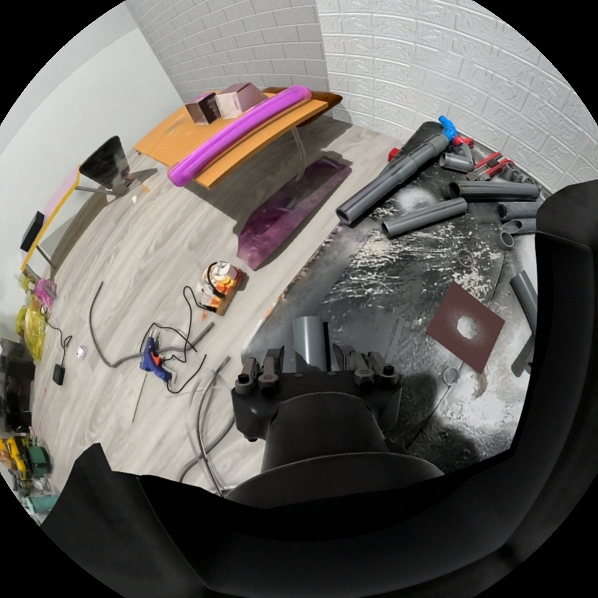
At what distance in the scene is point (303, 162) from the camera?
0.640 metres

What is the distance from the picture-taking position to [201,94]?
1.446ft

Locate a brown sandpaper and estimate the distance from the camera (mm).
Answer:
[446, 315], 246 mm

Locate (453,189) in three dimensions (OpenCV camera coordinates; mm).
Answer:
(240, -170, 288)

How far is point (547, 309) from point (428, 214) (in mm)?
320

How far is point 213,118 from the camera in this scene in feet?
1.607

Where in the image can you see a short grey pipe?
(312, 351)

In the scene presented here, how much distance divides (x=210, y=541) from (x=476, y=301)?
0.325 metres

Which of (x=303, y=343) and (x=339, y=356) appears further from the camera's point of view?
(x=303, y=343)

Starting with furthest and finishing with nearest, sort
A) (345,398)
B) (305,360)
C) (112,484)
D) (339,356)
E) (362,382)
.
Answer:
1. (305,360)
2. (339,356)
3. (362,382)
4. (345,398)
5. (112,484)

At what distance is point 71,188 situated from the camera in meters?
0.680

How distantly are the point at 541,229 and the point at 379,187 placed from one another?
1.070 ft

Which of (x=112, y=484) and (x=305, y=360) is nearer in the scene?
(x=112, y=484)

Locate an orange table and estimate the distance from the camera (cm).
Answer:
(253,146), 41.4 cm

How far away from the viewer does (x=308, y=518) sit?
11 mm

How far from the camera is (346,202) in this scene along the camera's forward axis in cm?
28.7

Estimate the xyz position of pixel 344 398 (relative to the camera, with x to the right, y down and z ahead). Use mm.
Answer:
(18, 39, 87)

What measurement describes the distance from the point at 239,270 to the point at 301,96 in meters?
0.466

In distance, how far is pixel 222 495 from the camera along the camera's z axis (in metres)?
0.415

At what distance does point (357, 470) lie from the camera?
0.037 m
